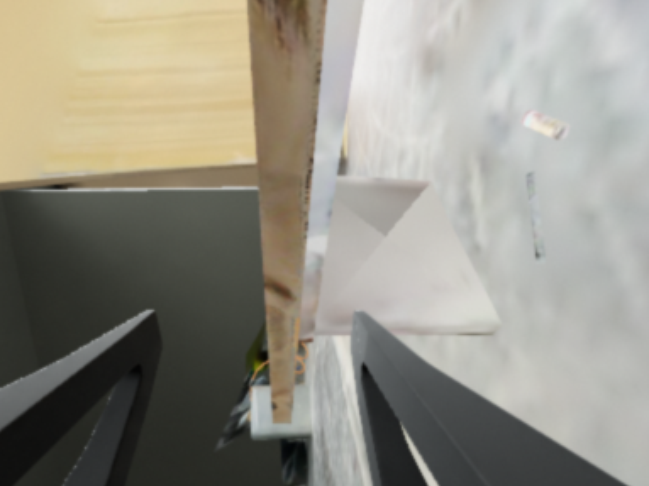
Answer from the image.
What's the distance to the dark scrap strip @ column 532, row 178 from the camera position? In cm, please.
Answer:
The camera is 30.5 centimetres from the dark scrap strip @ column 532, row 178.
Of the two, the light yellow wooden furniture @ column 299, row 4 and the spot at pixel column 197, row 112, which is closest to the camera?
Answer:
The light yellow wooden furniture @ column 299, row 4 is nearer.
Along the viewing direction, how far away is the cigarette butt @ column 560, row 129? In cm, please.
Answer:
It's about 27.1 centimetres away.
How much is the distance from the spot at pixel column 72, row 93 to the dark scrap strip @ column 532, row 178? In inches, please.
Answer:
45.4 inches
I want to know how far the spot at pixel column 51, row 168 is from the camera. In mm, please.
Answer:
It's roughly 932 millimetres from the lens.
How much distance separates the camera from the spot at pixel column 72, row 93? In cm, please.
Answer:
Somewhere near 91.7 centimetres.
